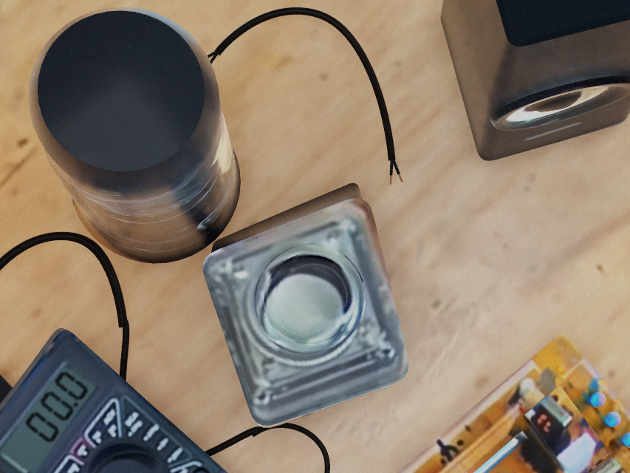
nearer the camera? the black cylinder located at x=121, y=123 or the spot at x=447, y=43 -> the black cylinder located at x=121, y=123
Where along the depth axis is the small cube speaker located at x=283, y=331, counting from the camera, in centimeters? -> 101.0 centimeters
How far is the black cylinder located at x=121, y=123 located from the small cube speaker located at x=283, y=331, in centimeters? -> 16.1 centimeters
